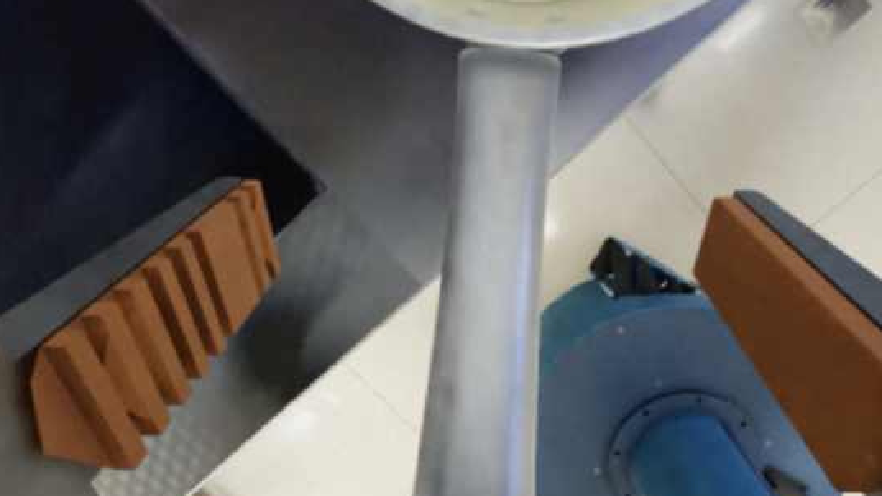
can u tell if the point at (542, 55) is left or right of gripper right
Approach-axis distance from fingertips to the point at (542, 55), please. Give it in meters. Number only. 0.078
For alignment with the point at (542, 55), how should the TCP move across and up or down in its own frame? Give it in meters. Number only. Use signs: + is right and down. 0.015, -0.015
